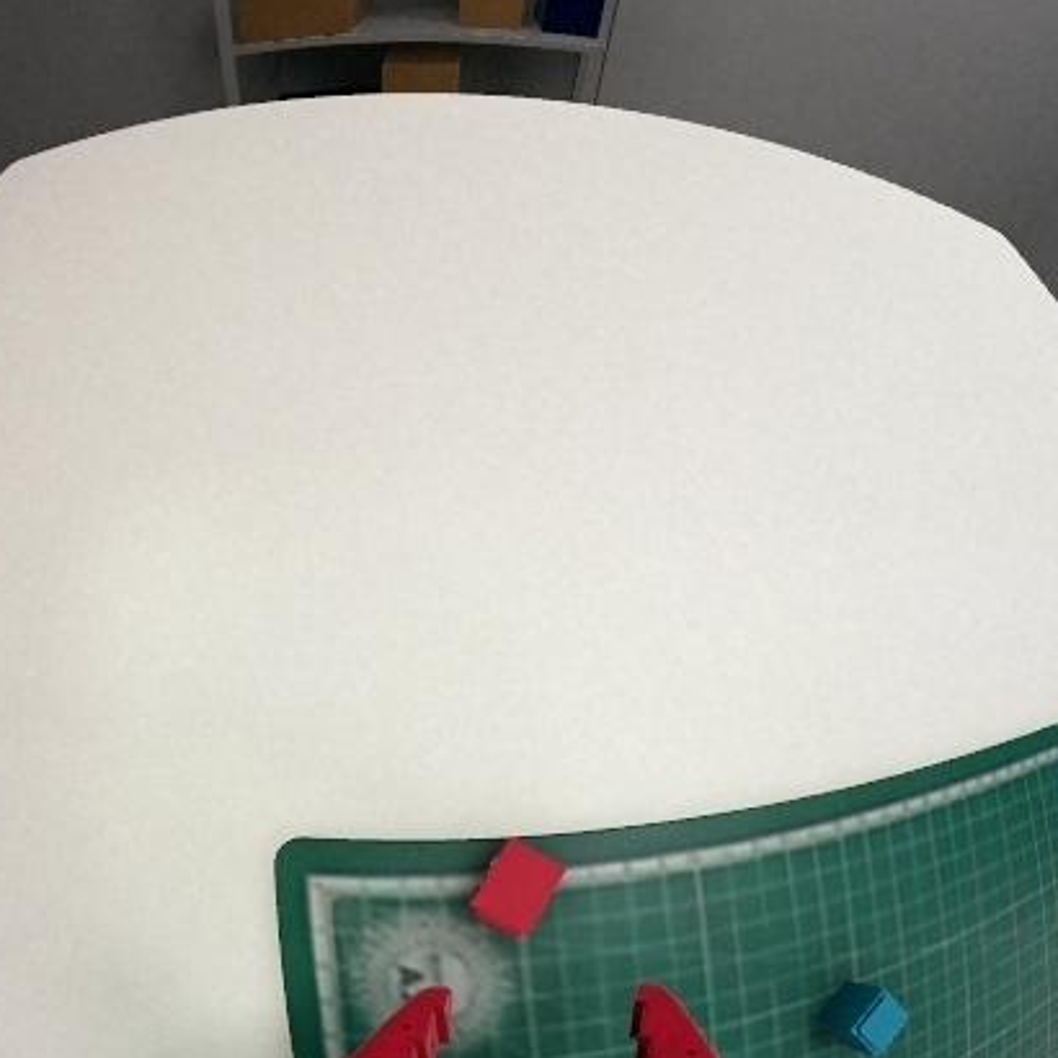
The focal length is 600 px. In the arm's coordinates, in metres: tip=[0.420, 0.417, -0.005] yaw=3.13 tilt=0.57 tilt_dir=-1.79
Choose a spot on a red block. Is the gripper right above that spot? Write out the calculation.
Red block: at (512, 878)
Where the gripper would land: (514, 958)
Error right in the image ≈ -0.002 m
Error up in the image ≈ 0.023 m
Image right, in the arm's axes = (cos(yaw), sin(yaw)) = (cos(3.13), sin(3.13)) = (-1.000, 0.012)
Image up, in the arm's axes = (-sin(yaw), cos(yaw)) = (-0.012, -1.000)
Move = error right × image right + error up × image up = -0.002 × (-1.000, 0.012) + 0.023 × (-0.012, -1.000) = (0.002, -0.023) m
New position = tip + move = (0.420, 0.417) + (0.002, -0.023) = (0.422, 0.394) m
Distance to move = √(0.002² + (-0.023)²) = 0.023 m
Lined up (within 0.02 m)? 0.023 ≥ 0.02, so no
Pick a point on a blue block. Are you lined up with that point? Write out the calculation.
Blue block: at (873, 1010)
Where the gripper would land: (514, 958)
Error right in the image ≈ 0.096 m
Error up in the image ≈ -0.025 m
Image right, in the arm's axes = (cos(yaw), sin(yaw)) = (cos(3.13), sin(3.13)) = (-1.000, 0.012)
Image up, in the arm's axes = (-sin(yaw), cos(yaw)) = (-0.012, -1.000)
Move = error right × image right + error up × image up = 0.096 × (-1.000, 0.012) + (-0.025) × (-0.012, -1.000) = (-0.096, 0.026) m
New position = tip + move = (0.420, 0.417) + (-0.096, 0.026) = (0.324, 0.443) m
Distance to move = √((-0.096)² + 0.026²) = 0.099 m
Lined up (within 0.02 m)? 0.099 ≥ 0.02, so no
